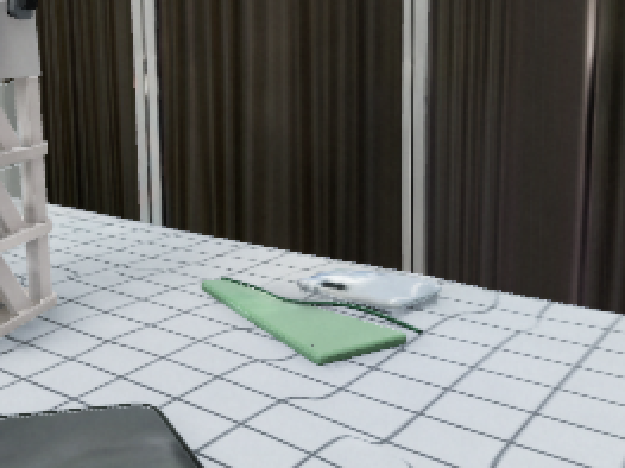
<question>Estimate the camera's range to the flat green wedge near column 312, row 331. Give it in mm. Digits only.</question>
<answer>529</answer>
<question>Does pixel column 20, row 343 appear deeper in the image than pixel column 39, row 405? Yes or no?</question>
<answer>yes</answer>
<question>What is the direct line distance between the flat green wedge near column 312, row 331 and pixel column 493, row 122? Give it in mm. Digits only.</question>
<answer>441</answer>
<question>ok so pixel column 269, row 362 and pixel column 357, row 212, which one is further away from the camera in this shot</question>
<answer>pixel column 357, row 212</answer>
<question>Give me the range from the camera to pixel column 493, row 122. Give it in mm. Digits only.</question>
<answer>878</answer>
<question>How far does pixel column 333, row 105 sit from pixel column 269, row 362? Give it in mm. Digits only.</question>
<answer>620</answer>
<question>For this image, determine the depth of pixel column 333, row 105. Give it in mm. Digits only.</question>
<answer>1060</answer>
<question>Estimate the distance that separates pixel column 39, row 405 and pixel column 431, row 89. Give it in mm. Digits only.</question>
<answer>681</answer>
